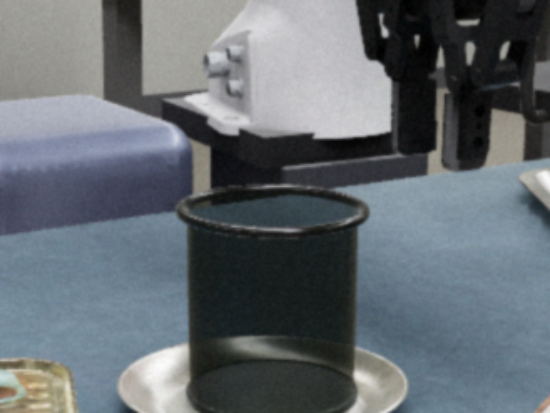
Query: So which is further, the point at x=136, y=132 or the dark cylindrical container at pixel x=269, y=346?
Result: the point at x=136, y=132
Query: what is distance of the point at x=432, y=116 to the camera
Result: 3 feet
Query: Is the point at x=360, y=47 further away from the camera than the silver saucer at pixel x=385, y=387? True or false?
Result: true
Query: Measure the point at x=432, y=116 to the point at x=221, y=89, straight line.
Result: 2 feet
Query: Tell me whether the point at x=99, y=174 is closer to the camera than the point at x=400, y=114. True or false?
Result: false
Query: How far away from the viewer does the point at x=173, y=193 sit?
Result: 4 feet
